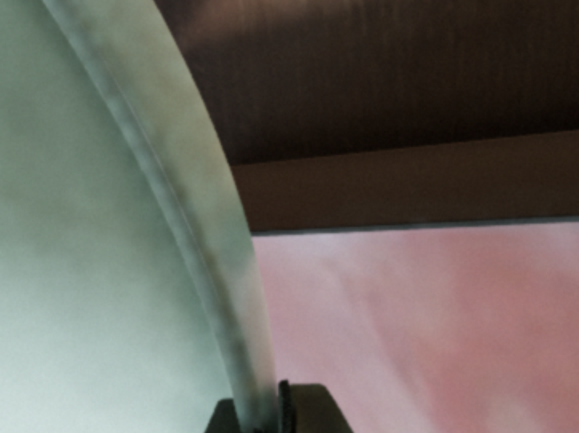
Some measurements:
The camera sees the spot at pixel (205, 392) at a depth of 11.7 centimeters.
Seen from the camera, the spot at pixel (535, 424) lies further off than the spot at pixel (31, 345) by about 9.2 centimeters.
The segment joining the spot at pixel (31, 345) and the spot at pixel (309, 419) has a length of 4.6 centimeters.
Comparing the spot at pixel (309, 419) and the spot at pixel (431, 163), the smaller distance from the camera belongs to the spot at pixel (309, 419).
